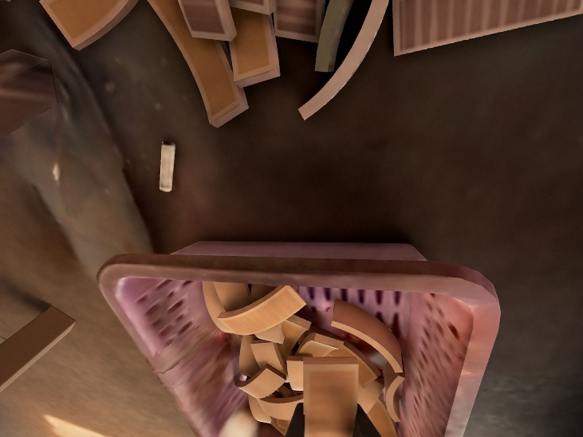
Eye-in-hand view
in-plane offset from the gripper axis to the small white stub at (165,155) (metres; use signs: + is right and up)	(-0.095, 0.111)
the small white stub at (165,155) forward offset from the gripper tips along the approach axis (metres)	0.076
